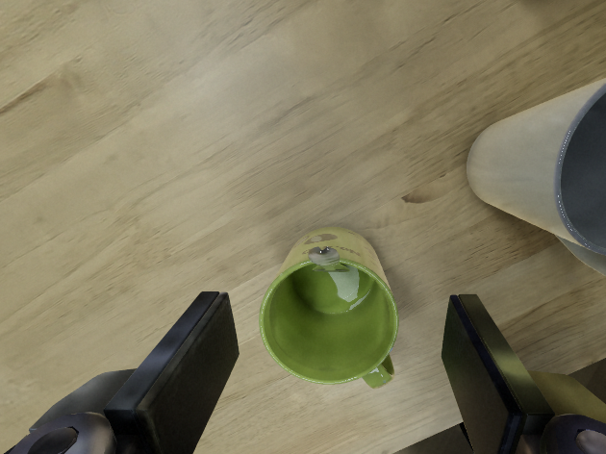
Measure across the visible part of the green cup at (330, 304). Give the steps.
Actual size ≈ 11.4 cm
Edges: (324, 384), (336, 227)
Apparent size = √((336 - 324)² + (384 - 227)²) = 157 px
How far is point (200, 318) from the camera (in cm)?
7.2
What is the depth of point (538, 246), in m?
0.287
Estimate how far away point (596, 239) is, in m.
0.173
